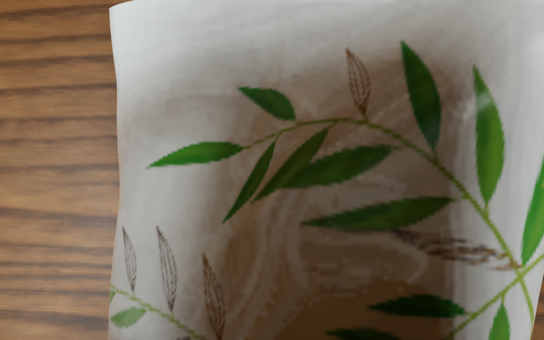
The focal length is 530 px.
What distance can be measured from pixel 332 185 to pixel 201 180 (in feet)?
0.069

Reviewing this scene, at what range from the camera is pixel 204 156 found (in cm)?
7.4

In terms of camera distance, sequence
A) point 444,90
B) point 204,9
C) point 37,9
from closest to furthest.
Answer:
point 444,90 < point 204,9 < point 37,9

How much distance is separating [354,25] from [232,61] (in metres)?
0.020

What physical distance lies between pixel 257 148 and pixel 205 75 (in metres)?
0.019

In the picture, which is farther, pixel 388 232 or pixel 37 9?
pixel 37 9

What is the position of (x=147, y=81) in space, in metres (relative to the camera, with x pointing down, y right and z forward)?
(-0.015, -0.021, 0.088)

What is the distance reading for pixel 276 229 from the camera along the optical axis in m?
0.063

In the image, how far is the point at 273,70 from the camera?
7.4cm

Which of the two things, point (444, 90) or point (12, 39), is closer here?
point (444, 90)

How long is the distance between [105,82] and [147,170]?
83mm

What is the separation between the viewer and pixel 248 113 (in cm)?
7.3

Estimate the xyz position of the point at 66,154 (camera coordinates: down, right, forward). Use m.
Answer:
(-0.004, -0.060, 0.153)

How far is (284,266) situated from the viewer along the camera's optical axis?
0.202ft

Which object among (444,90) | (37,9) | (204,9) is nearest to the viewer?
(444,90)

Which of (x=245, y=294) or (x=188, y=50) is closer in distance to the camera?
(x=245, y=294)

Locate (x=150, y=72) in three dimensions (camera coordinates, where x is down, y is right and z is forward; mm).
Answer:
(-16, -20, 89)

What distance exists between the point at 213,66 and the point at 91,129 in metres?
0.083

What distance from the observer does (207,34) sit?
8.4 cm

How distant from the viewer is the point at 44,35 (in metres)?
0.151

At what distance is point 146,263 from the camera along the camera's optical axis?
2.87 inches

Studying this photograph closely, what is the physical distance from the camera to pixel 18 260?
156mm

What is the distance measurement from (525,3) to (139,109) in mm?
57
